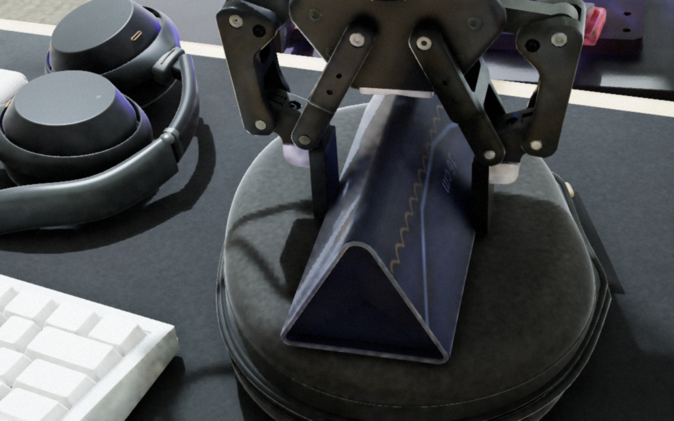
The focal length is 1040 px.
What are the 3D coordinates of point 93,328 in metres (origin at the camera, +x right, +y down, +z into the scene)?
(-0.112, 0.054, 0.479)

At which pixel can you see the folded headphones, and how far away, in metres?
(124, 54), 0.633 metres

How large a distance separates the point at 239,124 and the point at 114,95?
0.289 ft

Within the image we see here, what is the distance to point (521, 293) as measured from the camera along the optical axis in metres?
0.42

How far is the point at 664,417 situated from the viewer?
17.51 inches

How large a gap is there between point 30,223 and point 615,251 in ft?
1.02

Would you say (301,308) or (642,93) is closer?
(301,308)

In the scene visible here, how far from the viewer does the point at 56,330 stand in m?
0.47

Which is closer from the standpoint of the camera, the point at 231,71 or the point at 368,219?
the point at 368,219

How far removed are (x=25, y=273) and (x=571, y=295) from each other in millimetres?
287

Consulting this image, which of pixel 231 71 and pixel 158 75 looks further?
pixel 158 75

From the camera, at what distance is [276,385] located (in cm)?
42.5

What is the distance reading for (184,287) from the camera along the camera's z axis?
531mm

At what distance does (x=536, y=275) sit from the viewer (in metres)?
0.43

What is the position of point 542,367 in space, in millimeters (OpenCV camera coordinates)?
(81, 61, 408)

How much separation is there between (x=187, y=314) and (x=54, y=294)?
65 mm

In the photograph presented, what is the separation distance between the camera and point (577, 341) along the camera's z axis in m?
0.42

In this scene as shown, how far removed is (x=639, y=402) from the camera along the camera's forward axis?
45.2 centimetres
